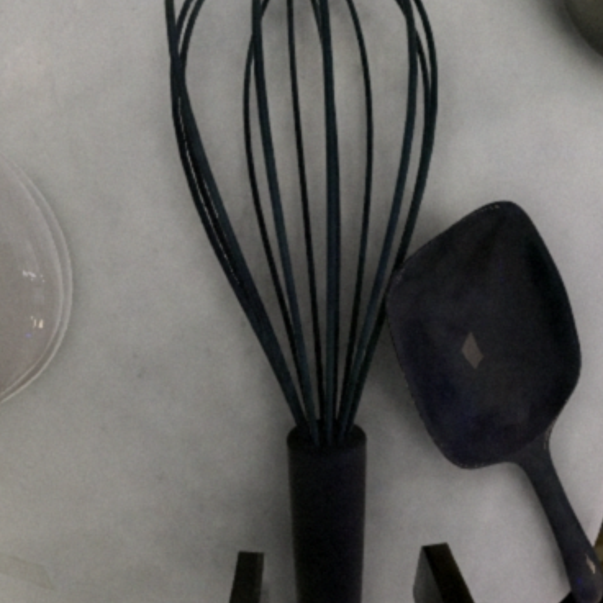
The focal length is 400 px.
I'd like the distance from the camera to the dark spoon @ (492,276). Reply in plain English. Depth: 9.8 centimeters.
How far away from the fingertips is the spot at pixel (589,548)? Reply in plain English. 11.9 centimeters from the fingertips.
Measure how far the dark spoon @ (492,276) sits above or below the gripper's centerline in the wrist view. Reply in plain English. Target offset 8.2 centimeters up.
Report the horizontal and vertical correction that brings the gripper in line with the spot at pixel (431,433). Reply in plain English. 2.3 centimeters right and 4.0 centimeters up, roughly.
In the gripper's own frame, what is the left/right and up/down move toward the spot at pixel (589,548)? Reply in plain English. It's 11.1 centimeters right and 3.4 centimeters down.
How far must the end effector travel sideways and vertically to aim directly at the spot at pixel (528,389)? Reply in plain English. Correction is 6.1 centimeters right and 4.5 centimeters up.
